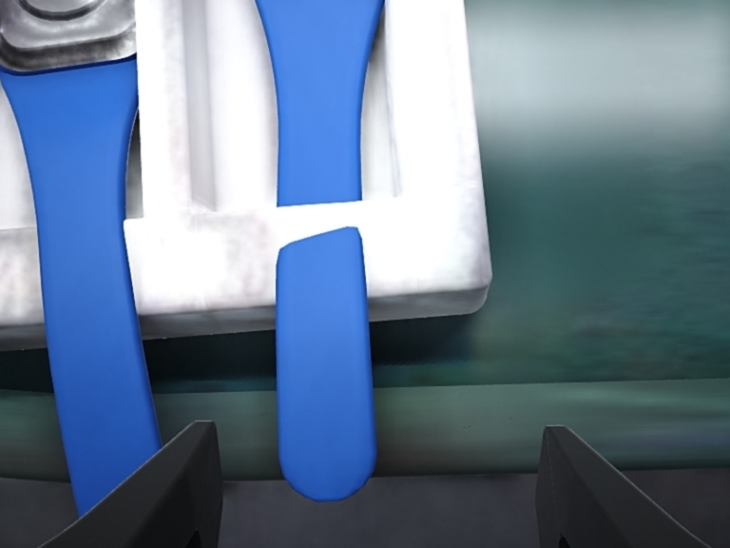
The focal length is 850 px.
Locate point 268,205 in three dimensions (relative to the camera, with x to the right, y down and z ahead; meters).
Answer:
(-0.023, -0.016, 0.200)

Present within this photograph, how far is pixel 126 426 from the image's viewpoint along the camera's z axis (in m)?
0.175

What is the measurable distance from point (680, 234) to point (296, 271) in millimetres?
98

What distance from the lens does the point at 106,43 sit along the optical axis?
0.195 m

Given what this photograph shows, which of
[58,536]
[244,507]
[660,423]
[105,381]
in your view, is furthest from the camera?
[244,507]

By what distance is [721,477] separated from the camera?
924mm

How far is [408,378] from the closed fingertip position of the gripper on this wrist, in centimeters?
8.9

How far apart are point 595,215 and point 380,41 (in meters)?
0.068

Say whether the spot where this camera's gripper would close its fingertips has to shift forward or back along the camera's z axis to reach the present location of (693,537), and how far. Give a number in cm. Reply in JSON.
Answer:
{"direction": "back", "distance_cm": 3.7}

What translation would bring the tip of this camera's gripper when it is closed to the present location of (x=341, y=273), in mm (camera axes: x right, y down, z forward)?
(-7, -26, 60)

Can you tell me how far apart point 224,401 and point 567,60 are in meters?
0.122

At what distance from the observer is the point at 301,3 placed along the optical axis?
197mm

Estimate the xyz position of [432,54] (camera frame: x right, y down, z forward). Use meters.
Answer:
(0.015, -0.049, 0.188)

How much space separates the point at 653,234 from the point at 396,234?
0.070 m

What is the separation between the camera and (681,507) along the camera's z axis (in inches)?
36.19

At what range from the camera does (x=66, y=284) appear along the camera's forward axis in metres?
0.178

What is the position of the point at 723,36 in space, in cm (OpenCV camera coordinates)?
(9.2, -6.1, 21.7)

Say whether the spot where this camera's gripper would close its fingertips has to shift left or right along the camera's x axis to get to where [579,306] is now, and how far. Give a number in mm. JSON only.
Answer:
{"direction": "right", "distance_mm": 51}

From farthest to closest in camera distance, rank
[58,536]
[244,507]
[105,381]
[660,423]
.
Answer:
[244,507]
[660,423]
[105,381]
[58,536]

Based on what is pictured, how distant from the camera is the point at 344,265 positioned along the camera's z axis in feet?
0.587

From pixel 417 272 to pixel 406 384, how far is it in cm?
3.8

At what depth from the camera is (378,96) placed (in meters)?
0.204

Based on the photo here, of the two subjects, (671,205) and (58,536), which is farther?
(671,205)

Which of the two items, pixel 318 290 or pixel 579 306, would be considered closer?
pixel 318 290

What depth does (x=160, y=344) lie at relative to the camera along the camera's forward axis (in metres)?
0.208

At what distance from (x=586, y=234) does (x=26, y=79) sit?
0.139 m
